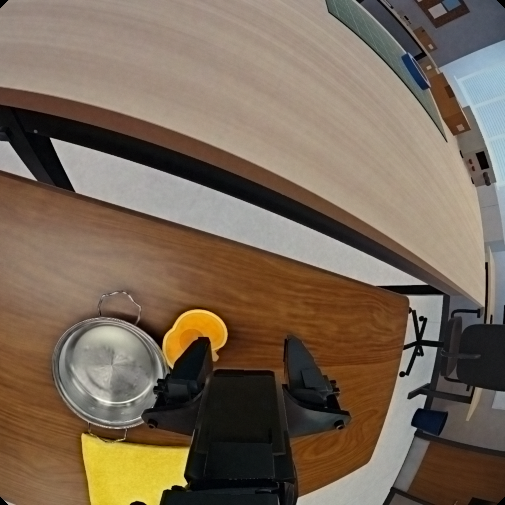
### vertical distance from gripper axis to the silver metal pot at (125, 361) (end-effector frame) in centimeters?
3.4 cm down

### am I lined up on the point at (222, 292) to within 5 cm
Yes

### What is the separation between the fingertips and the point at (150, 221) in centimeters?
14.0 cm

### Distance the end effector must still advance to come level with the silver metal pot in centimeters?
1.8 cm

